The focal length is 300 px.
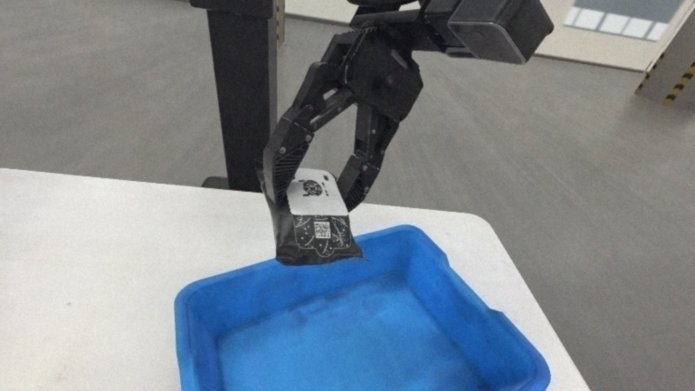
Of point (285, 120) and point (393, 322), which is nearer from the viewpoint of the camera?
point (285, 120)

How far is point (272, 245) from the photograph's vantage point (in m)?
0.474

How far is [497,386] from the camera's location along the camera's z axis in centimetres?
32.9

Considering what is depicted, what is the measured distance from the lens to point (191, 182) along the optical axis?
177.9cm

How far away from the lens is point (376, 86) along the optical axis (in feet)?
0.822

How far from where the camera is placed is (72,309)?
351 mm

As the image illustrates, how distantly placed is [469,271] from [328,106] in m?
0.375

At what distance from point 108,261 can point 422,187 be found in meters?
1.889

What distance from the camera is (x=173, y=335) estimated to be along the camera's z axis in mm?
344

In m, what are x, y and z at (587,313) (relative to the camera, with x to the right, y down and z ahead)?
(1.131, 0.556, 1.404)

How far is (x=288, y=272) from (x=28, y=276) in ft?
1.083

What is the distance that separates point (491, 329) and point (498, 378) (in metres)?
0.052

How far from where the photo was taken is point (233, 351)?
0.337m

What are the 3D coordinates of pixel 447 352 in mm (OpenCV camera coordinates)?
(125, 196, 372)

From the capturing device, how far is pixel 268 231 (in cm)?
49.8

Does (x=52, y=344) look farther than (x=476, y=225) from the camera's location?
No

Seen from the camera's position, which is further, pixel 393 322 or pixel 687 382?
pixel 687 382
